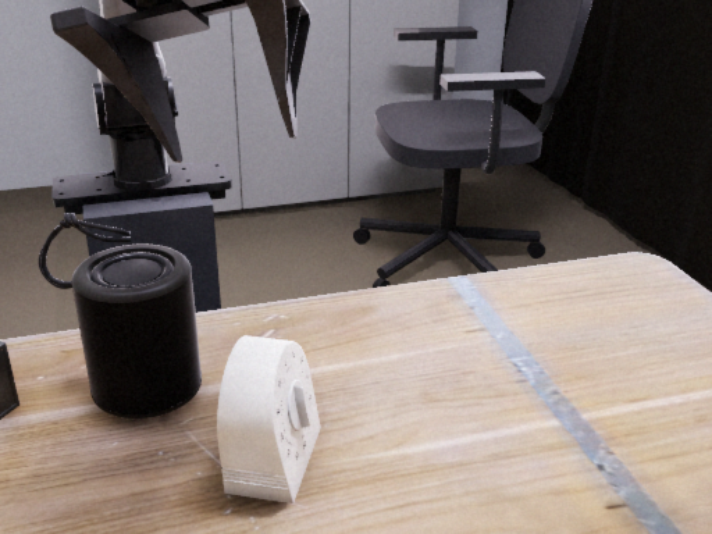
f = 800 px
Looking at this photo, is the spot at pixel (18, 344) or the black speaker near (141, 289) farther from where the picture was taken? Between the spot at pixel (18, 344) and the black speaker near (141, 289), the object deeper in the scene is the spot at pixel (18, 344).
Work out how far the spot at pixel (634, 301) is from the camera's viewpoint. In this image, the depth of the spot at pixel (634, 301) is roughly 723 mm.
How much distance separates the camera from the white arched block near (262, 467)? The depth of the white arched block near (262, 467) is 487 mm.
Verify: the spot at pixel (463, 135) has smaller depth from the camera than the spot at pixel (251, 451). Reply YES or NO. NO
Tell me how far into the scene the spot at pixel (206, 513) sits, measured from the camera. Seen from the camera, the spot at pixel (206, 513) lies at a depth of 490 mm.
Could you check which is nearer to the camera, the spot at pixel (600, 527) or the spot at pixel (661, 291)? Looking at the spot at pixel (600, 527) and the spot at pixel (661, 291), the camera sits closer to the spot at pixel (600, 527).
